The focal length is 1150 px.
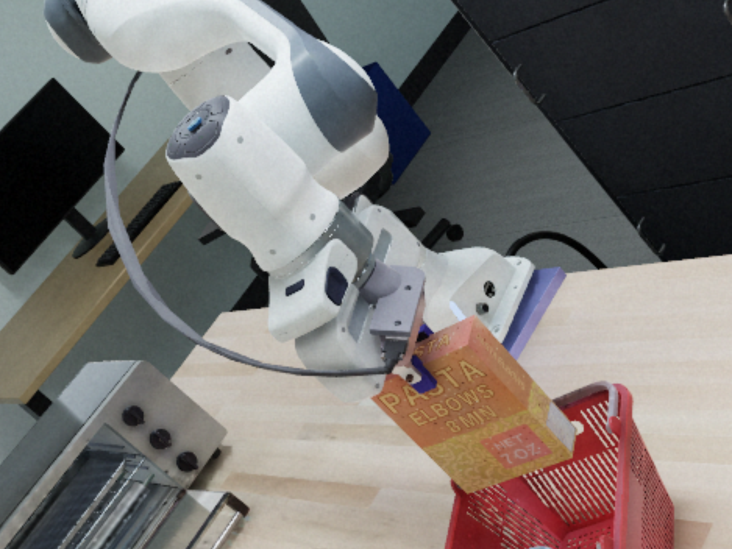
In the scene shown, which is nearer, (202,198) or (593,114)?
(202,198)

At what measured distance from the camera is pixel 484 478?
1101 mm

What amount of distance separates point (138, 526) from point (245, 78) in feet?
2.766

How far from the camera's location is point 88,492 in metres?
1.888

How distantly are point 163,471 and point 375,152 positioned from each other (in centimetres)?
72.8

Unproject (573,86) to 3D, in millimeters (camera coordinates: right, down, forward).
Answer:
(296, -268, 1636)

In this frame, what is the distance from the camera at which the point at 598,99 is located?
1.629 metres

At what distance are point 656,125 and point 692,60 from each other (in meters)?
0.148

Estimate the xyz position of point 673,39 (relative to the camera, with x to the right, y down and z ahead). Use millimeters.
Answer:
(393, -301, 1467)

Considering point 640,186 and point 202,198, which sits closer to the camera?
point 202,198

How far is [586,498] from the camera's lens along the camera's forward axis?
120.1 centimetres

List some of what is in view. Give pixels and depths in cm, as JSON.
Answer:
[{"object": "red basket", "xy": [462, 548], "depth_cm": 112.9}]

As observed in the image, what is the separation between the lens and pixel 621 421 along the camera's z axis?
1077 mm

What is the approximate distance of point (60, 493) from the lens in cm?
196.4

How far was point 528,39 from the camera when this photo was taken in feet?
5.285

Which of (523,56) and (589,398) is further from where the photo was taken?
(523,56)

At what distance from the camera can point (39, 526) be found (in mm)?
1924

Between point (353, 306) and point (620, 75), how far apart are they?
0.767 meters
